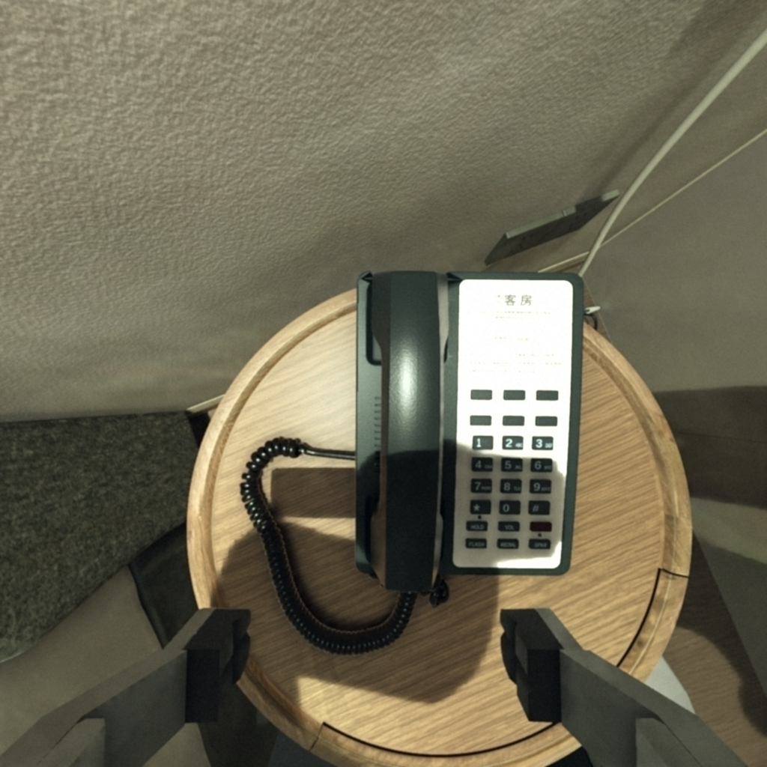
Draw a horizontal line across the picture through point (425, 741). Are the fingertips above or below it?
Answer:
above
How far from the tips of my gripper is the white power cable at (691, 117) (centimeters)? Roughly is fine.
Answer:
38 cm
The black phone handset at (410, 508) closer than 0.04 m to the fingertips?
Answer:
no
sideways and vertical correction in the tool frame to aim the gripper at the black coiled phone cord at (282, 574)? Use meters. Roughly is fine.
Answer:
0.07 m left; 0.06 m down
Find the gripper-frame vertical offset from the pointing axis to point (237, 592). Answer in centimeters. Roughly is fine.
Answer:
8 cm down
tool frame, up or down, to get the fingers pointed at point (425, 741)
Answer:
down
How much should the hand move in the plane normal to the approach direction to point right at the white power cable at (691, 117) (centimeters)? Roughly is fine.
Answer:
23 cm right; 28 cm up
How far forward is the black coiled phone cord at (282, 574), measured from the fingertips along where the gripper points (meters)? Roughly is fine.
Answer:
0.13 m
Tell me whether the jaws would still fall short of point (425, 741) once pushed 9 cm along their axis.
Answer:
yes
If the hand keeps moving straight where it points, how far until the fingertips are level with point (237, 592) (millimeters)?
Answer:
142 mm
